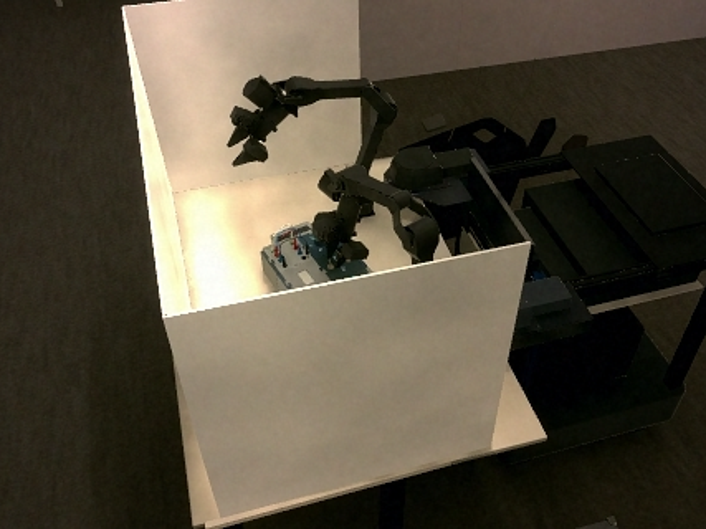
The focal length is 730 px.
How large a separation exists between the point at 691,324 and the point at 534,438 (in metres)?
0.822

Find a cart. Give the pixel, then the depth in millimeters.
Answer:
(614, 387), 2340 millimeters

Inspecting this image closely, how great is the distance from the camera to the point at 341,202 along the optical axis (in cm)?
177.8

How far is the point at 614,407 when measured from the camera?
2.300 meters

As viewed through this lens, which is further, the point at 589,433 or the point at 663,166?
the point at 589,433

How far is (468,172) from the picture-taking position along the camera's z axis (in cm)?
210.2

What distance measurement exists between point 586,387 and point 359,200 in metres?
1.097

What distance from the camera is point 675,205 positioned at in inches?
79.67

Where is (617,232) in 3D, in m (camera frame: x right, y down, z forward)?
(0.756, -0.092, 2.070)

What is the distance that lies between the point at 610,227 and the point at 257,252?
102.1 centimetres

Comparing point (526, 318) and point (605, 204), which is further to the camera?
point (605, 204)

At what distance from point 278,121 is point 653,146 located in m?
1.189

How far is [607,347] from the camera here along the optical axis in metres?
2.214

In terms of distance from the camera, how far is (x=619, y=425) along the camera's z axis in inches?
93.49

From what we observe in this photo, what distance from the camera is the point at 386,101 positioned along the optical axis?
1953 millimetres

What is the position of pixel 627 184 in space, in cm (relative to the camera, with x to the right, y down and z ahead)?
(79.5, -23.2, 209.7)

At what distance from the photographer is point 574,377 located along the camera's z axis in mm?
2278
